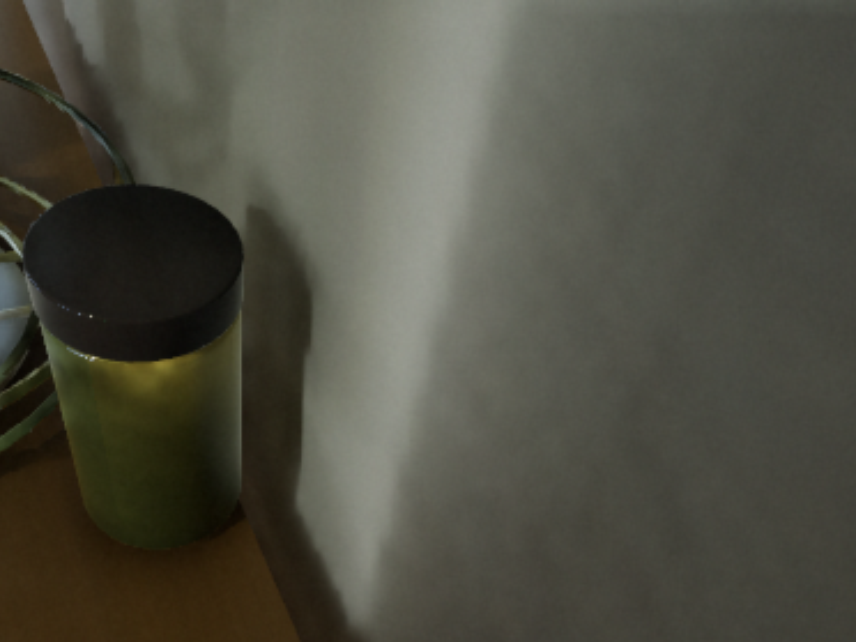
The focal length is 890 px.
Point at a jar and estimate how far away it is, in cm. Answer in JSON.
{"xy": [139, 355], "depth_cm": 18.0}
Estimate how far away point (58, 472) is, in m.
0.250
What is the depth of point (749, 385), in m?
0.091
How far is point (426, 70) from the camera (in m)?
0.131
